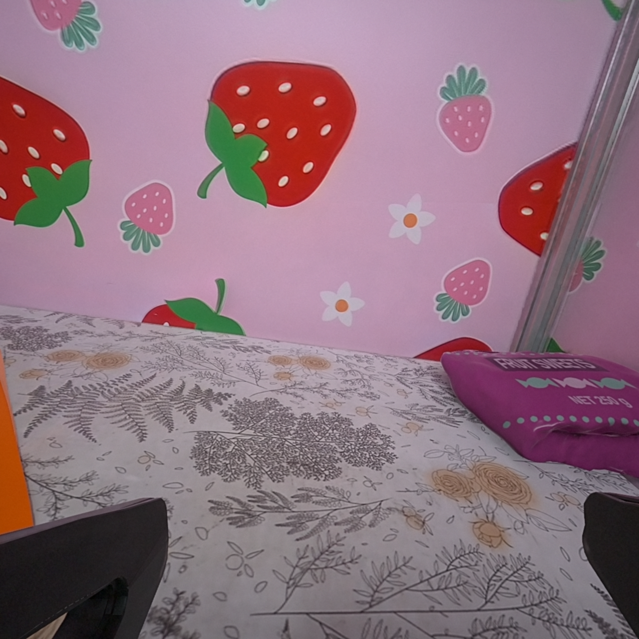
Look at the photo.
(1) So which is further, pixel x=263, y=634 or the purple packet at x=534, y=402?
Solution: The purple packet at x=534, y=402.
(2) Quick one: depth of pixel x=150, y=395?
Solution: 29.0 centimeters.
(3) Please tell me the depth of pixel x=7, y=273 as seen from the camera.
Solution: 46.9 centimeters.
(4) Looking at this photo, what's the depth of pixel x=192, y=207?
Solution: 44.8 centimeters.
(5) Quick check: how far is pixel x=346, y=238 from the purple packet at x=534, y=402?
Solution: 29.1 centimeters.
